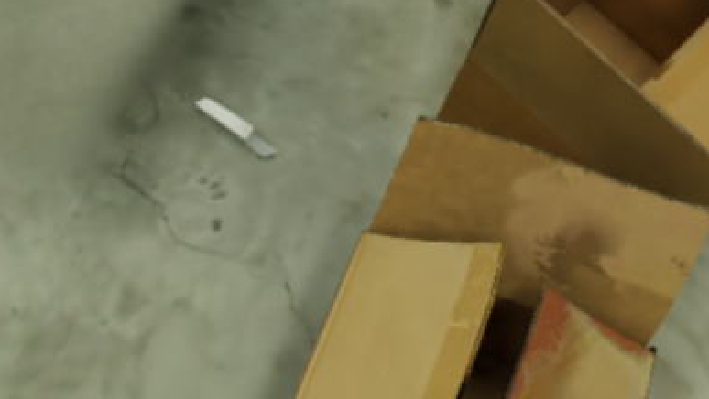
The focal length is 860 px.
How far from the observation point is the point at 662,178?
809 mm

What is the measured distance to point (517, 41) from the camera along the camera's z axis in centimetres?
83.7

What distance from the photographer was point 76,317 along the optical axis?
963 mm

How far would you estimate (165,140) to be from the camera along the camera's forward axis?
1.06 metres

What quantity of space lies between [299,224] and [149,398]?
0.849ft

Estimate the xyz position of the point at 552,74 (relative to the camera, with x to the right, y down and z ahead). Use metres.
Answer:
(0.192, -0.122, 0.830)

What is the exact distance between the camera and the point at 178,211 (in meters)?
1.03

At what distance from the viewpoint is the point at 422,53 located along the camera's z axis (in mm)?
1157

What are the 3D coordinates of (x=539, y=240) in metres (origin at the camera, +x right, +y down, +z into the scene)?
(0.168, 0.037, 0.778)

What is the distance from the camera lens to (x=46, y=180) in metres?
1.02

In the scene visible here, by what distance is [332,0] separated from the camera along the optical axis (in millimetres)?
1169

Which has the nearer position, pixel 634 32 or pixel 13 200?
pixel 13 200

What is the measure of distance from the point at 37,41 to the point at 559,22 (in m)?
0.66

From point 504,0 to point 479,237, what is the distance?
0.23 metres

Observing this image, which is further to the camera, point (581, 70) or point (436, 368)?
point (581, 70)

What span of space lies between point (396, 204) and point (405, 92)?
0.37 m

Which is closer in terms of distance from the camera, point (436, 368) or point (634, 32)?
point (436, 368)

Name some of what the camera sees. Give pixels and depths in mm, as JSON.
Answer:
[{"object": "white utility knife", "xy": [217, 110], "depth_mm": 1070}]
